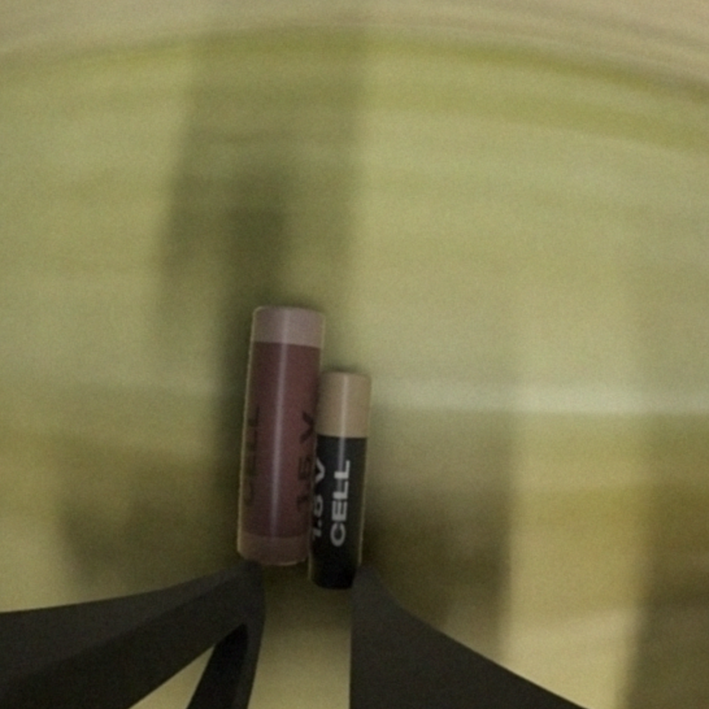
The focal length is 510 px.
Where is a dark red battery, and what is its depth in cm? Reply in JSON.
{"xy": [270, 538], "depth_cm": 8.7}
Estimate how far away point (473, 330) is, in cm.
10.7
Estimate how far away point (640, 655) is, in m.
0.096
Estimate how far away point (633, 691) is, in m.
0.094
